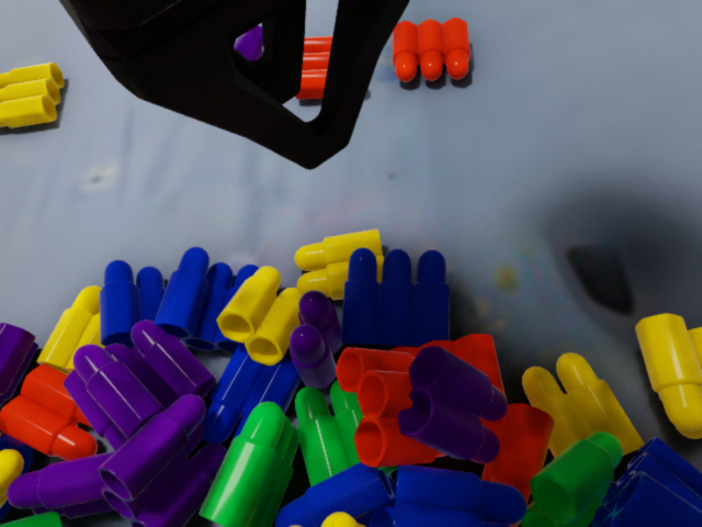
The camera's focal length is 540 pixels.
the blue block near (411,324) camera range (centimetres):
21
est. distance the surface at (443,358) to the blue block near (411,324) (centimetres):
5
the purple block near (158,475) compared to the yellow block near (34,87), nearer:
purple block
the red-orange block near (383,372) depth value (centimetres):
17
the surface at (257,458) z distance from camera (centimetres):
16
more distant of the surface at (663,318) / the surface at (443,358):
surface at (663,318)
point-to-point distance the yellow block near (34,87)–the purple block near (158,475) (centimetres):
24
